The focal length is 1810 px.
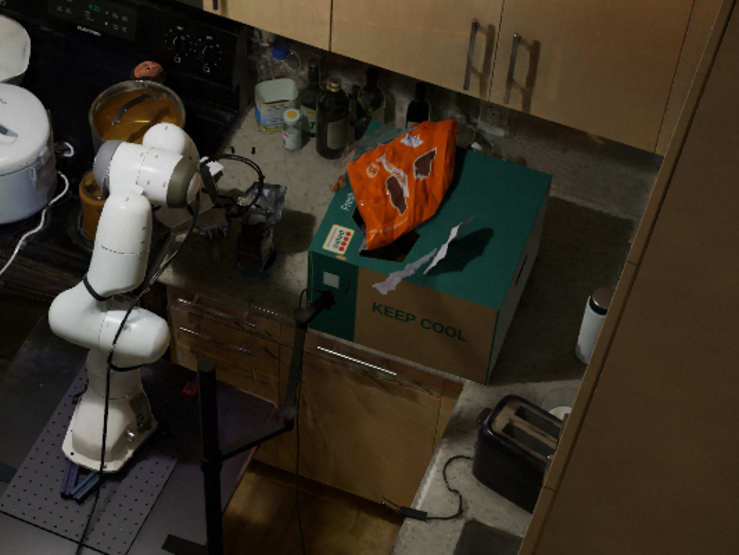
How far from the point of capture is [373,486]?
4.739 m

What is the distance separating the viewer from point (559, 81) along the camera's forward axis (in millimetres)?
3748

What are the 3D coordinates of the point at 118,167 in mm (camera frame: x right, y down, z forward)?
(-503, -221, 3641)

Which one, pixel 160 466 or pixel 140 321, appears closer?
pixel 140 321

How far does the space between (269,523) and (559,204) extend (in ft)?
3.932

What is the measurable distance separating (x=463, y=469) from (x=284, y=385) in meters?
0.672

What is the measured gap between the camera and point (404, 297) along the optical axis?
13.119ft

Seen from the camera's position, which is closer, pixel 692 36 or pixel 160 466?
pixel 692 36

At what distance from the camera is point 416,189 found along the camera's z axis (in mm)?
4031

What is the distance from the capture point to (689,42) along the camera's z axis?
3536mm

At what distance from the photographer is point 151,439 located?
4012 mm

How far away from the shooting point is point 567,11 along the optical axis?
359.0 cm

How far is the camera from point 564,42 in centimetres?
365.7

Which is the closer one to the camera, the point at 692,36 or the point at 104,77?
the point at 692,36

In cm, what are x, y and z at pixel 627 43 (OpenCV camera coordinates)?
(51.3, -46.4, 359.7)

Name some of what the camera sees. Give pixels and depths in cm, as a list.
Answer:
- white rice cooker (11, 189): 416.6 cm
- clear plastic bottle (280, 74): 439.2 cm
- orange plastic bag (390, 203): 401.7 cm

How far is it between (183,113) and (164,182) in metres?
0.732

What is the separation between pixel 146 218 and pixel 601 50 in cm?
97.1
